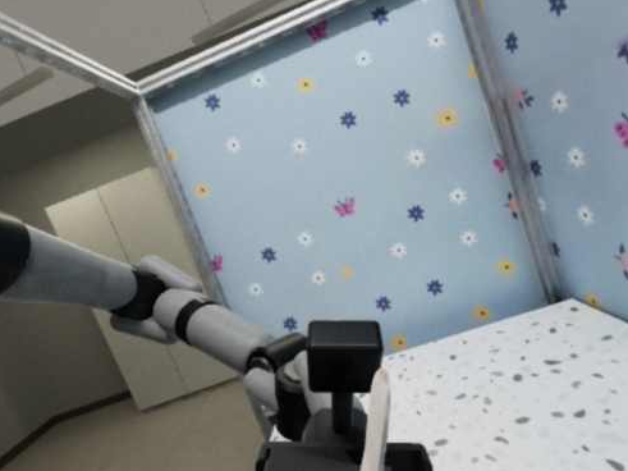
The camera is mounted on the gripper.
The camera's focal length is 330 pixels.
Depth reading at point [384, 213]? (in m) Roughly is fine. Just the number.
Answer:
0.78
With point [37, 298] as zero, what's the depth of point [399, 282]? (in m) Roughly is fine. Just the number.
Answer:
0.43
Given point [574, 319] and point [383, 333], return the one farther from the camera.
Answer:
point [383, 333]
What's the depth to point [435, 99]? (in m) Roughly is fine. Just the number.
Answer:
0.75
What's the spatial distance between point [384, 213] and point [397, 154]? (in m) Roughly is fine. Just the number.
Answer:
0.14
Length of the straight line joining point [37, 298] and point [383, 333]? (in m) Roughly is fine. Just the number.
Answer:
0.68
point [397, 154] further than 1.2m from cam
(yes/no)
Answer:
No.
